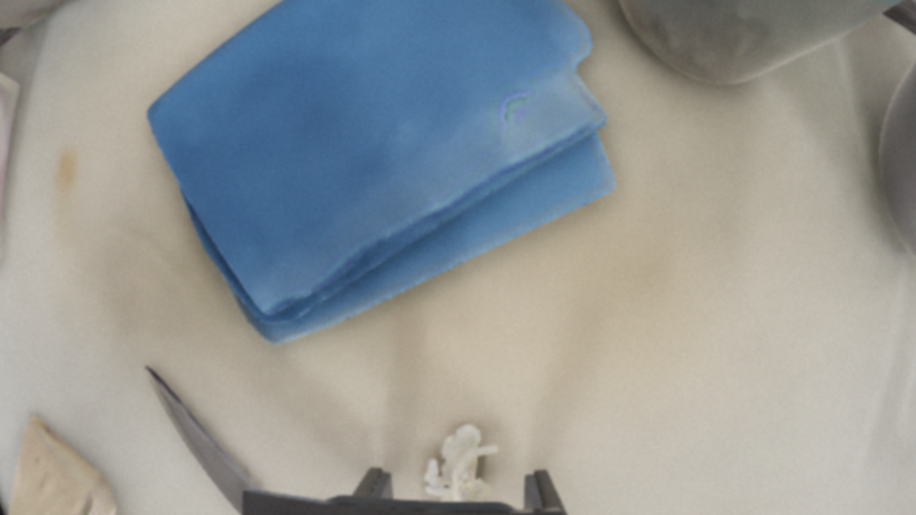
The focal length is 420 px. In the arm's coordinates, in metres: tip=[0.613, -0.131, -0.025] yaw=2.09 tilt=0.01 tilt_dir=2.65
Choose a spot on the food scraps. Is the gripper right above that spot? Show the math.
Food scraps: pixel (460, 475)
Going straight down, the gripper lands at: (458, 488)
Error right in the picture ≈ 0.001 m
Error up in the picture ≈ 0.005 m
Picture right, in the arm's axes = (cos(yaw), sin(yaw)) = (cos(2.09), sin(2.09)) = (-0.496, 0.868)
Picture up, in the arm's axes = (-sin(yaw), cos(yaw)) = (-0.868, -0.496)
Move = error right × picture right + error up × picture up = 0.001 × (-0.496, 0.868) + 0.005 × (-0.868, -0.496) = (-0.005, -0.002) m
Target = tip + move = (0.613, -0.131) + (-0.005, -0.002) = (0.608, -0.133) m
Length of the move = √((-0.005)² + (-0.002)²) = 0.005 m
Lined up (within 0.02 m)? 0.005 < 0.02, so yes
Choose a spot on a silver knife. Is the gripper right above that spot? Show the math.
Silver knife: pixel (233, 478)
Going straight down, the gripper lands at: (458, 488)
Error right in the picture ≈ -0.091 m
Error up in the picture ≈ -0.009 m (measured parallel to the ground, though from here the point appears above the landing spot)
Picture right, in the arm's axes = (cos(yaw), sin(yaw)) = (cos(2.09), sin(2.09)) = (-0.496, 0.868)
Picture up, in the arm's axes = (-sin(yaw), cos(yaw)) = (-0.868, -0.496)
Move = error right × picture right + error up × picture up = -0.091 × (-0.496, 0.868) + (-0.009) × (-0.868, -0.496) = (0.053, -0.075) m
Target = tip + move = (0.613, -0.131) + (0.053, -0.075) = (0.666, -0.206) m
Length of the move = √(0.053² + (-0.075)²) = 0.092 m
Lined up (within 0.02 m)? 0.092 ≥ 0.02, so no
